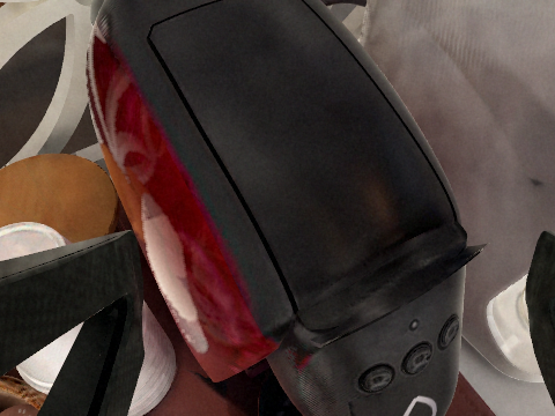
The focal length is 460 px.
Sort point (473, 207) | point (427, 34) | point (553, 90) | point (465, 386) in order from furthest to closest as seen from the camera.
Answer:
point (465, 386) → point (473, 207) → point (427, 34) → point (553, 90)

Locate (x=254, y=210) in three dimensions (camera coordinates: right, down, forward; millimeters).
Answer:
(-7, 1, 148)

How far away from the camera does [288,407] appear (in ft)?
1.05

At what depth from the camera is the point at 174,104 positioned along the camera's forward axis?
0.544 feet

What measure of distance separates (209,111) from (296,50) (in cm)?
4.3

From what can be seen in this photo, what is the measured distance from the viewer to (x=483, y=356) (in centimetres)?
36.9

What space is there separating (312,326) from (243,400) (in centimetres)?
24.0

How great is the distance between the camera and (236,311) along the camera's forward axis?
0.16m

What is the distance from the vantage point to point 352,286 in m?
0.15

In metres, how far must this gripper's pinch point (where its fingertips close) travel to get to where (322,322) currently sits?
0.07

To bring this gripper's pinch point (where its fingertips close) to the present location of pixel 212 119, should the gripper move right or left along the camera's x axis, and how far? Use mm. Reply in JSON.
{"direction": "left", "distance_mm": 32}

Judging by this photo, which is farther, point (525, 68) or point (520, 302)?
point (520, 302)

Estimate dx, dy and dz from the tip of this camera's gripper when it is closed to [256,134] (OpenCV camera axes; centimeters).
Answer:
(-1.7, -3.5, 7.4)

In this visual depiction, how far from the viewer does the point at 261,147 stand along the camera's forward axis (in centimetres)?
15.4

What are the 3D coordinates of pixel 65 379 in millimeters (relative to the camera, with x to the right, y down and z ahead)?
(-31, 25, 68)

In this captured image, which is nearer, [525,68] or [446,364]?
[446,364]

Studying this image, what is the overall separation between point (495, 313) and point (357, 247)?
0.27m

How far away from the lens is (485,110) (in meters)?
0.26

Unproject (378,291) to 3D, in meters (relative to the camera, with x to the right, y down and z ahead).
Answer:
(0.033, 0.027, 0.149)

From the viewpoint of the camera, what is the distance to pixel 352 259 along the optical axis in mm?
145

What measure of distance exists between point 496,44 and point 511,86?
0.02 metres

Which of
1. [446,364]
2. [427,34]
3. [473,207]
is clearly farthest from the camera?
[473,207]

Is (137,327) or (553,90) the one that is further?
(553,90)

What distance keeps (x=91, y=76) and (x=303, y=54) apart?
0.10 meters

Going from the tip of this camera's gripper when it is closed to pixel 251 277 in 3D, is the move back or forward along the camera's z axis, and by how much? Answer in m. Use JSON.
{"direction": "forward", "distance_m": 0.066}

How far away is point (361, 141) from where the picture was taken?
15.9 cm
